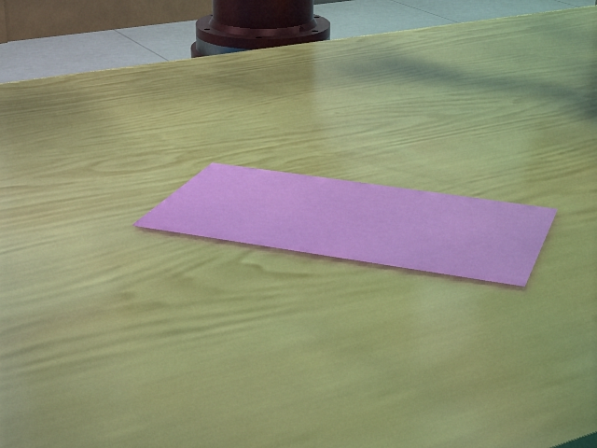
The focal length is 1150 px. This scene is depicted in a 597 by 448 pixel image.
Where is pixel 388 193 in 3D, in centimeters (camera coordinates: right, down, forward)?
(5.3, -1.8, 68.1)

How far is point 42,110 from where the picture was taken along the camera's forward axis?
839mm

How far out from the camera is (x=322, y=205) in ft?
2.174

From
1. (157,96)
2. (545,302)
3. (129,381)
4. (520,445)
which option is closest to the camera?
(520,445)

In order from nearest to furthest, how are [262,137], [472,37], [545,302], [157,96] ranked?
[545,302], [262,137], [157,96], [472,37]

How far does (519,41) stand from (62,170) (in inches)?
19.20

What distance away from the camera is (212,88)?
35.23 inches

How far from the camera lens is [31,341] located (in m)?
0.517

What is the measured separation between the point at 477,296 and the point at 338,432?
0.460 feet

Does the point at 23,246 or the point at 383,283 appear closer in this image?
the point at 383,283

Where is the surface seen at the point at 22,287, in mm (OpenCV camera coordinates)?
(-137, 31, 568)

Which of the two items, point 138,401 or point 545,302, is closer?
point 138,401

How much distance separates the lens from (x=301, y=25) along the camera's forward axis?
111.5 cm

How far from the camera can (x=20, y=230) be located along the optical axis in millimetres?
634

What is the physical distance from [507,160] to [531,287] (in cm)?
18.9

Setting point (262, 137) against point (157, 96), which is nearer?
point (262, 137)

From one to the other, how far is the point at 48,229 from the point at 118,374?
0.170m

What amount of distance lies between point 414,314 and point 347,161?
0.216 m

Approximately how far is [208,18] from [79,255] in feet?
1.987

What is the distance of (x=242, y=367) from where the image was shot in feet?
1.629

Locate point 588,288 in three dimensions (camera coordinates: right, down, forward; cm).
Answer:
(14.4, 3.2, 56.9)

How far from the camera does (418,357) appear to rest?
19.90 inches

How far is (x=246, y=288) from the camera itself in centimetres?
56.8
